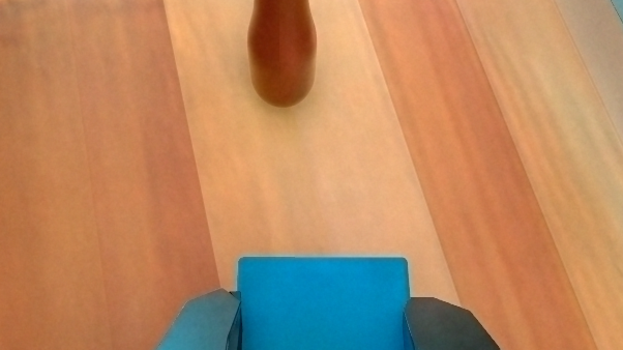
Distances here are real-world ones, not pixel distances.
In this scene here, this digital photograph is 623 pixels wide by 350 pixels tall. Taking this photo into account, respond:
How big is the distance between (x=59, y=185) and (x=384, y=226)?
0.090 meters

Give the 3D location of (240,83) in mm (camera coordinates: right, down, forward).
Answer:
(-21, -27, 225)

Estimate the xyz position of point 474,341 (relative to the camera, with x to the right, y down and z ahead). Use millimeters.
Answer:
(25, 25, 115)

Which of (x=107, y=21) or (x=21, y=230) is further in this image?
(x=107, y=21)

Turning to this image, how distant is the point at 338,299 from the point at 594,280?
103mm

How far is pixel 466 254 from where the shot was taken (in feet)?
0.668

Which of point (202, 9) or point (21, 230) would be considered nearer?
point (21, 230)

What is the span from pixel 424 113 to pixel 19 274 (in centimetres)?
12.1

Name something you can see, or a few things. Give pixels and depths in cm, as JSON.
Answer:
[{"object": "dark red wooden skittle", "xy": [282, 24], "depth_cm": 18.7}]

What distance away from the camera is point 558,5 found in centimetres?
24.1

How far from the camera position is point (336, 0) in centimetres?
24.0

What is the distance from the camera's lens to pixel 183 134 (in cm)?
21.7

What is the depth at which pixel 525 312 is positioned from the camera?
19.7 centimetres

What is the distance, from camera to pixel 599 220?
209 millimetres

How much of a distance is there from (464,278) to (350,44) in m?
0.080

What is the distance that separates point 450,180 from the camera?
0.213 meters

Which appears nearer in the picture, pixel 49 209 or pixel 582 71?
pixel 49 209

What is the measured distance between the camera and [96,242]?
0.664 feet
